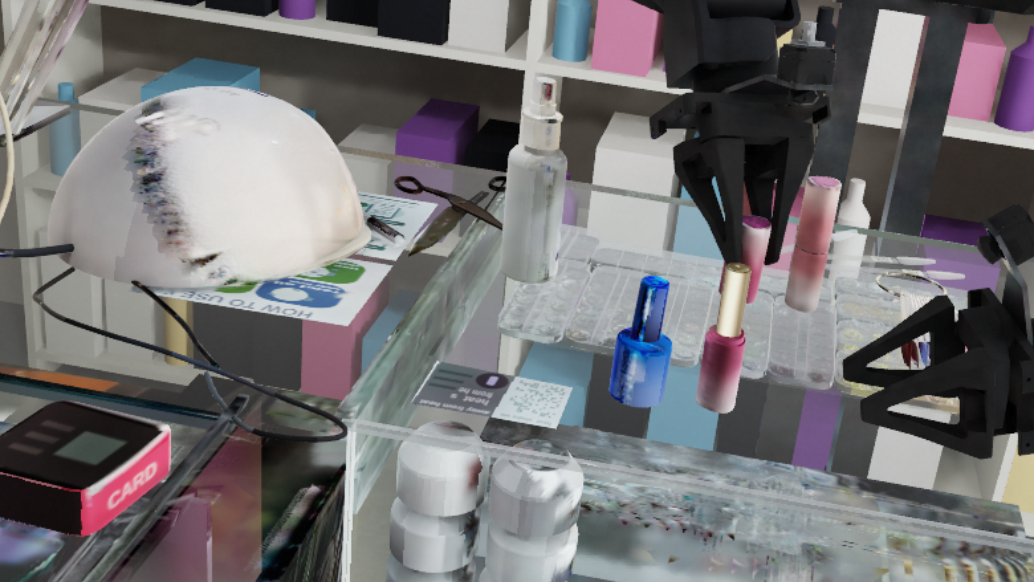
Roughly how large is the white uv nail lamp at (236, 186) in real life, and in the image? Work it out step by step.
Real size ≈ 20.4 cm
Opposite edges: (58, 186), (356, 186)
Size in the image = 356 − 58 = 298 px
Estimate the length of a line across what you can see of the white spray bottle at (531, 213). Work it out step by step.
Real size ≈ 4.2 cm
Opposite edges: (503, 211), (561, 216)
Size in the image = √((561 − 503)² + (216 − 211)²) = 58 px
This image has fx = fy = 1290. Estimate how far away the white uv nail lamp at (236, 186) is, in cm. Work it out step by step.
Distance = focal length × real size / size in the image = 1290 × 20.4 / 298 = 88.3 cm
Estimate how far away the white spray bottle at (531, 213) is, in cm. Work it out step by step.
Distance = focal length × real size / size in the image = 1290 × 4.2 / 58 = 93.4 cm
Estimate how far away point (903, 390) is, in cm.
76.3
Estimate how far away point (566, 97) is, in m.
2.67
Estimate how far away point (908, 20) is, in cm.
226.6
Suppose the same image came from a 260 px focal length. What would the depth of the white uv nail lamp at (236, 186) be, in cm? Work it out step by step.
Distance = focal length × real size / size in the image = 260 × 20.4 / 298 = 17.8 cm
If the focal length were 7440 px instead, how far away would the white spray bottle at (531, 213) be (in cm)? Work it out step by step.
Distance = focal length × real size / size in the image = 7440 × 4.2 / 58 = 538.8 cm
